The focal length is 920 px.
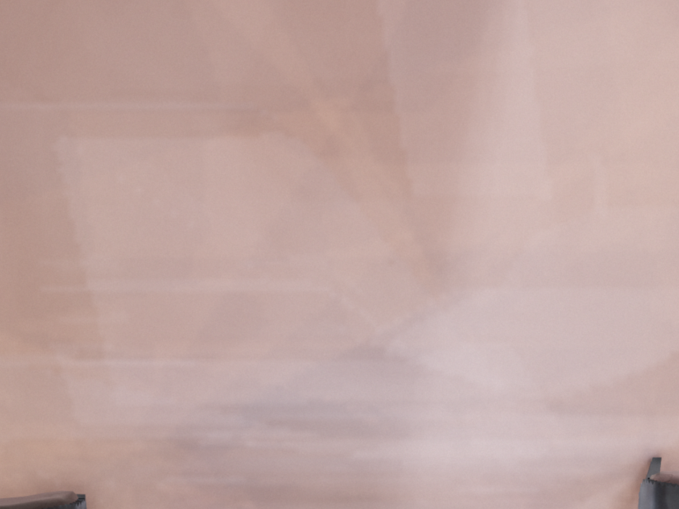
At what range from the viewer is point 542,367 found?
0.076 meters

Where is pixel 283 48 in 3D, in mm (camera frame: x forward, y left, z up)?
(61, 4, 14)

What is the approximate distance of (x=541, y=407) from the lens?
0.079m

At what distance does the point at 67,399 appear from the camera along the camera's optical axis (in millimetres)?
81

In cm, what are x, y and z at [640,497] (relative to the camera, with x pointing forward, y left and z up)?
(7.9, -2.6, -2.1)

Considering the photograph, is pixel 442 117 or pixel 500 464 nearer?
pixel 442 117

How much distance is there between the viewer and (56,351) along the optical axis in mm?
78

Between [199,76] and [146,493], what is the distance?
0.044m

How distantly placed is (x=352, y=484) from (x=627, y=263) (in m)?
0.034

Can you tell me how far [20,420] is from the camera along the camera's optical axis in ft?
0.272

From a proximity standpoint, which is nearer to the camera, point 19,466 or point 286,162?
point 286,162

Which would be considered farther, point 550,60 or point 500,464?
point 500,464

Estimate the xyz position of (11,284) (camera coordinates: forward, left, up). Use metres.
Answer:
(0.074, 0.026, -0.002)

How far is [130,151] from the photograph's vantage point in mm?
66

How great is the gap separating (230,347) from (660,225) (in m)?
0.036

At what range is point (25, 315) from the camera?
76 millimetres

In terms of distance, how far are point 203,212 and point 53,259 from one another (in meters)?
0.013

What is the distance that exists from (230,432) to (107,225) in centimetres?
2.3

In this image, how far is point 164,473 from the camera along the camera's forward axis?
0.282 ft

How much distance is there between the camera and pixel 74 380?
80 millimetres
